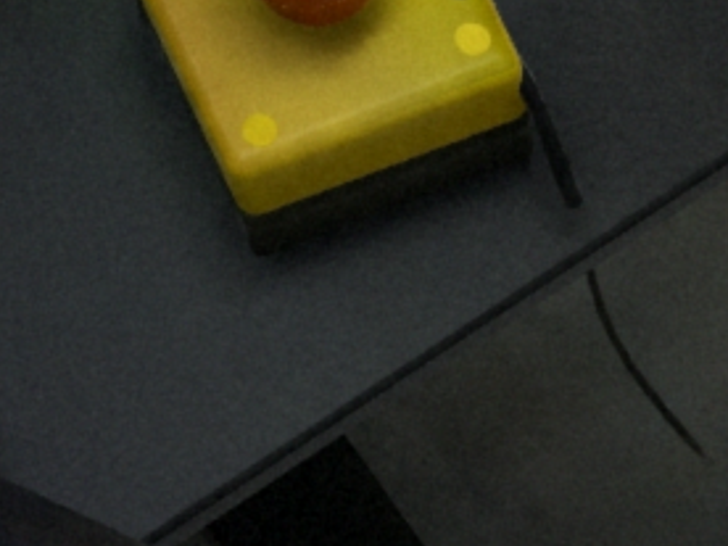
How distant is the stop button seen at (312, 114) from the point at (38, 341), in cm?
9.1
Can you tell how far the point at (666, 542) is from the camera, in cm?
174.0
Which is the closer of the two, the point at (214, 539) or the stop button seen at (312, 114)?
stop button seen at (312, 114)
